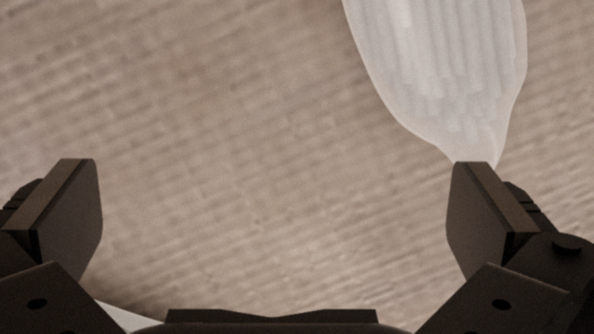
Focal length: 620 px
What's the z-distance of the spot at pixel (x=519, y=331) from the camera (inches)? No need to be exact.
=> 3
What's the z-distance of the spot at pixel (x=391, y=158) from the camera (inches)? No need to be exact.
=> 13
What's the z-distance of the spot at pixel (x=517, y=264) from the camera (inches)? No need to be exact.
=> 4
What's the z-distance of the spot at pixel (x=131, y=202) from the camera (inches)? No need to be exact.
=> 13
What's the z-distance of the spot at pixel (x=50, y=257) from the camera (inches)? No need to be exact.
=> 5
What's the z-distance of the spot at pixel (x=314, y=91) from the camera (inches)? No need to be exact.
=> 12
